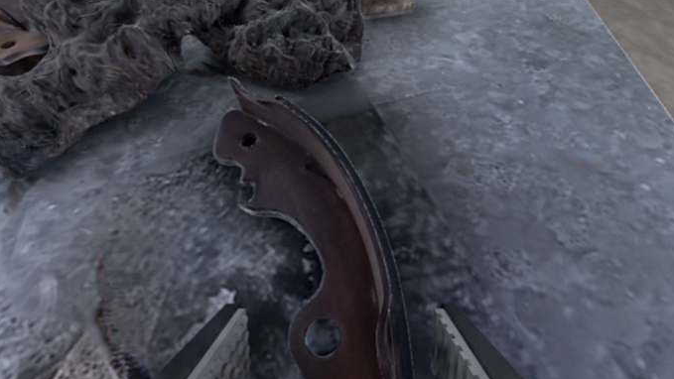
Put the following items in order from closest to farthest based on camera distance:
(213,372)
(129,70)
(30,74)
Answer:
(213,372)
(129,70)
(30,74)

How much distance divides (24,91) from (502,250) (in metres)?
0.245

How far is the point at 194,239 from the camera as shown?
0.111m

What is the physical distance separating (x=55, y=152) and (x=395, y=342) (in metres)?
0.186

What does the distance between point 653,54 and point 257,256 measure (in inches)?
70.84

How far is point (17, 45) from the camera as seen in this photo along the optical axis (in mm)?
157

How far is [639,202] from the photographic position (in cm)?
10.8

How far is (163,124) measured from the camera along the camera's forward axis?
146 millimetres

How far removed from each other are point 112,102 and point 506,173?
212mm

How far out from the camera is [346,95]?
15.2 centimetres

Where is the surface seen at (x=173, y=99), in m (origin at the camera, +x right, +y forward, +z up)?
(-0.106, 0.157, 0.058)

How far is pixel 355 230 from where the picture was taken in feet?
0.287

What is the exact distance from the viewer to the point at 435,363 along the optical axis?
72 mm

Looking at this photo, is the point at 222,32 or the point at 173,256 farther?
the point at 222,32

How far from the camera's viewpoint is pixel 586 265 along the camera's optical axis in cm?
9.6

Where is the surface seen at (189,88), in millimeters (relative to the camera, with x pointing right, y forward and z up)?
(-99, 161, 68)

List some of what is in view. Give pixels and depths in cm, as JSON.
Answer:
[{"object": "rusty brown brake shoe", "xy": [361, 306], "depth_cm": 7.5}]

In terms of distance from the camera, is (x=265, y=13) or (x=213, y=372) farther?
(x=265, y=13)
